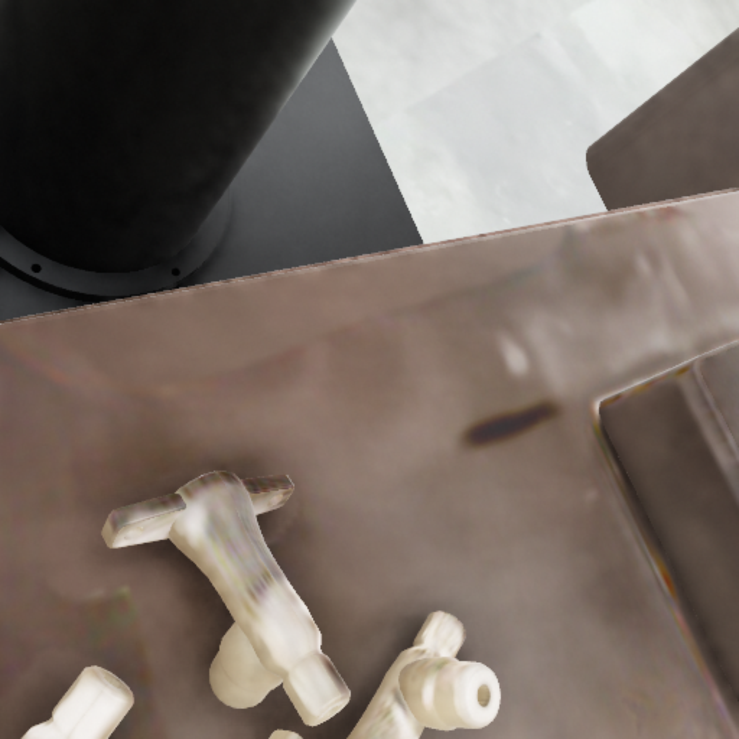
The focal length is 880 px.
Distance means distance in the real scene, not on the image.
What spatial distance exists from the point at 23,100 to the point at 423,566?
40.0 centimetres

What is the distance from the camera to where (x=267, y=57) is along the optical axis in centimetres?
41.9

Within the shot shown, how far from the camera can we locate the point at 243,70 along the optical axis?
0.42 metres

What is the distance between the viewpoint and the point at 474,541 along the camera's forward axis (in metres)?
0.18

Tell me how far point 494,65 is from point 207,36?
1.24 meters

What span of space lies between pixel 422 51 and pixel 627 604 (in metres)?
1.39

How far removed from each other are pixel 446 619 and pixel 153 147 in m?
0.37

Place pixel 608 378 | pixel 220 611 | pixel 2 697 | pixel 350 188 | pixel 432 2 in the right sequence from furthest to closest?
pixel 432 2, pixel 350 188, pixel 608 378, pixel 220 611, pixel 2 697

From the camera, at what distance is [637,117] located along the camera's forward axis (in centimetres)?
39.4

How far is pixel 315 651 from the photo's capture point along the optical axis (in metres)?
0.13

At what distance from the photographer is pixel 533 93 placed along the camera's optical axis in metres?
1.57

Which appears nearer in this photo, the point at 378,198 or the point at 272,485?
the point at 272,485

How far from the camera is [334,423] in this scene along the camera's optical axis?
175 millimetres

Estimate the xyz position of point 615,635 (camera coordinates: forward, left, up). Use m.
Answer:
(0.191, -0.054, -0.058)

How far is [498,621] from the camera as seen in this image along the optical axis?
17.8 cm

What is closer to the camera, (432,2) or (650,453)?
(650,453)

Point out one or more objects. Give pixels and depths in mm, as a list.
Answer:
- pipe fitting [257, 661]: 134 mm

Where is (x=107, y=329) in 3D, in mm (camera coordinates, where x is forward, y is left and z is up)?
(159, 47, 7)
